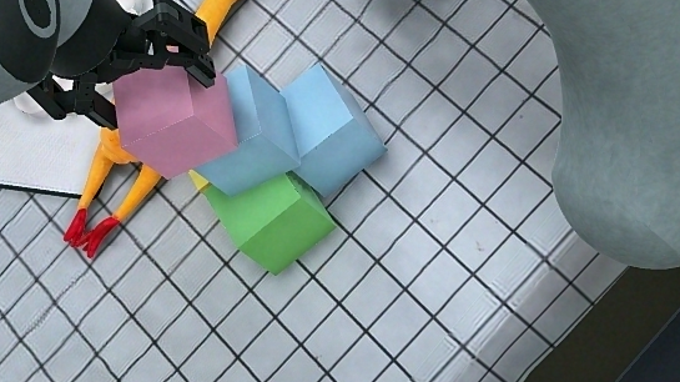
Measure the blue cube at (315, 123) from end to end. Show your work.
Actual span ≈ 9.8 cm
Endpoints: (287, 86), (354, 175)
Span in the image = √((354 − 287)² + (175 − 86)²) = 111 px
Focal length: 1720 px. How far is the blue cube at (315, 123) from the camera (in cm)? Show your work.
Distance = focal length × actual span ÷ span in the image = 1720 × 9.8 ÷ 111 = 151.9 cm
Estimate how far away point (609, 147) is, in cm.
94.6
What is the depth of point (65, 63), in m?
1.282
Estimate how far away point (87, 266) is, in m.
1.626
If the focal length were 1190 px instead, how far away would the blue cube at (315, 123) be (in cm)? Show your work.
Distance = focal length × actual span ÷ span in the image = 1190 × 9.8 ÷ 111 = 105.1 cm
